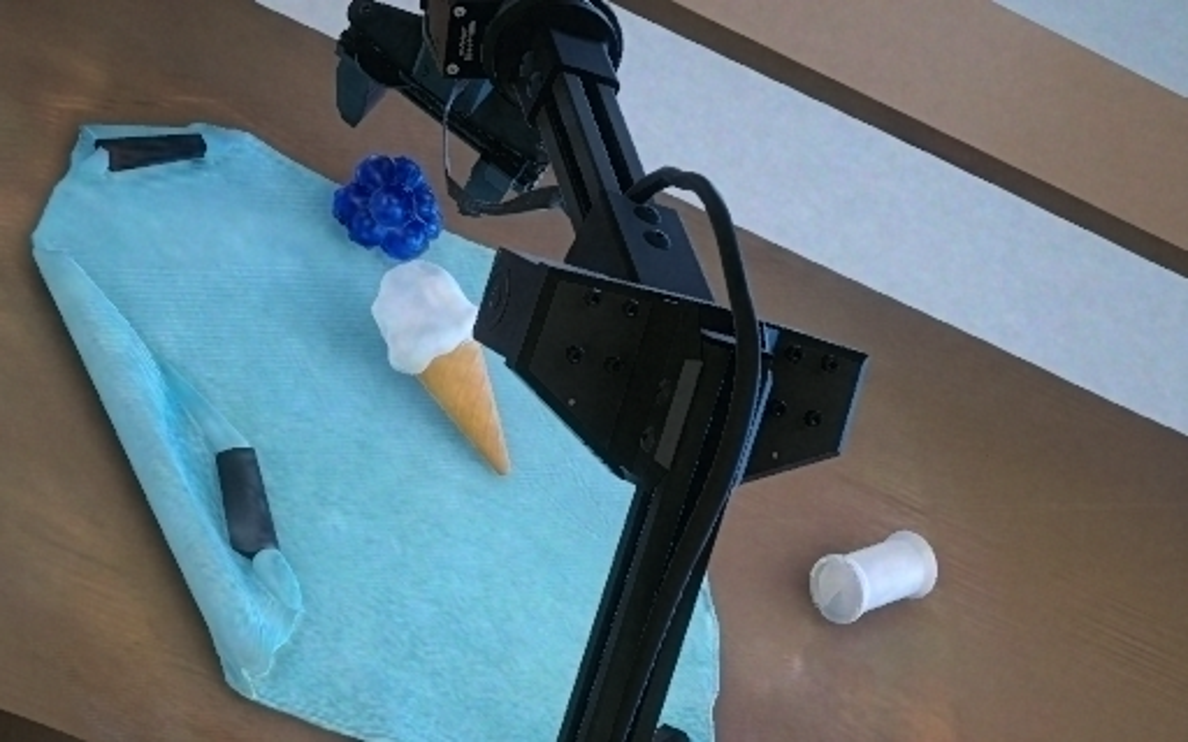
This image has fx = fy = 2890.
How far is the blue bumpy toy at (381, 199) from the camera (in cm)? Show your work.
Actual size ≈ 4.4 cm
Edge pixels: (355, 173), (429, 246)
Size in pixels = √((429 − 355)² + (246 − 173)²) = 104 px
Distance from the camera = focal length × actual size / size in pixels = 2890 × 4.4 / 104 = 122.3 cm
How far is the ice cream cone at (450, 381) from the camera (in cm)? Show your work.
Actual size ≈ 7.9 cm
Edge pixels: (407, 262), (474, 447)
Size in pixels = √((474 − 407)² + (447 − 262)²) = 197 px
Distance from the camera = focal length × actual size / size in pixels = 2890 × 7.9 / 197 = 115.9 cm
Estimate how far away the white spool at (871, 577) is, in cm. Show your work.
Actual size ≈ 5.7 cm
Edge pixels: (812, 598), (935, 555)
Size in pixels = √((935 − 812)² + (598 − 555)²) = 130 px
Distance from the camera = focal length × actual size / size in pixels = 2890 × 5.7 / 130 = 126.7 cm
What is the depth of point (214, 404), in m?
1.111
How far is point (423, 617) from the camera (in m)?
1.086
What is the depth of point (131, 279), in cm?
113.7
